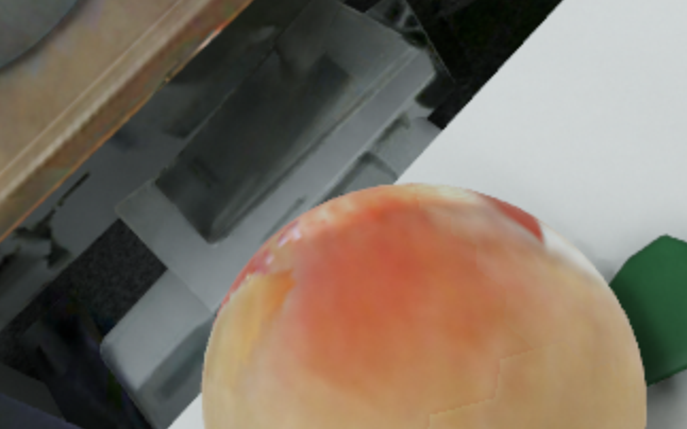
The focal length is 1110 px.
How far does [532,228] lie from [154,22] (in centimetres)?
30.2

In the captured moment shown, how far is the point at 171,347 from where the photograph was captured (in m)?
1.079

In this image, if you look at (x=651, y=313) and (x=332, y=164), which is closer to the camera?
(x=651, y=313)

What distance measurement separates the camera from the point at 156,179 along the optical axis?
3.834ft

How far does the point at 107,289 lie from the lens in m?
1.315

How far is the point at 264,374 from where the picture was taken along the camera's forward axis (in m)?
0.158

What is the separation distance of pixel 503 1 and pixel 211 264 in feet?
1.437

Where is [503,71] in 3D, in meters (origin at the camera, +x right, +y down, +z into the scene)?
(0.037, -0.033, 0.257)

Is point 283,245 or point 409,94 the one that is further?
point 409,94

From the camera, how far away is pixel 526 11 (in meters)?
1.199

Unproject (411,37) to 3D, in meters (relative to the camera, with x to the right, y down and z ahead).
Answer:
(0.066, -0.172, 1.086)

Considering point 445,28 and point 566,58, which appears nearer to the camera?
point 566,58

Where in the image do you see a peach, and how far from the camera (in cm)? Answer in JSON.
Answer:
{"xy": [428, 410], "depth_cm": 15.0}

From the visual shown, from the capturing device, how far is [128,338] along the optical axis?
1.111 meters

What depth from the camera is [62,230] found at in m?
1.329

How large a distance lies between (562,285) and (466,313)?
0.019m

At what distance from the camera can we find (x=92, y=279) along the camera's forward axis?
133.5cm

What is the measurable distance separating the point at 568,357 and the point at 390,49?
912mm
